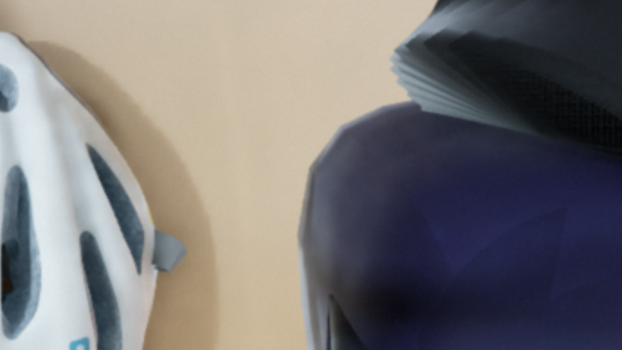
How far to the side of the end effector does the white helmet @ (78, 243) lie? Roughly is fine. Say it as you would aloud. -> fourteen centimetres left
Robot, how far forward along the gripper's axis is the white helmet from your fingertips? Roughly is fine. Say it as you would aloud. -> twenty-seven centimetres
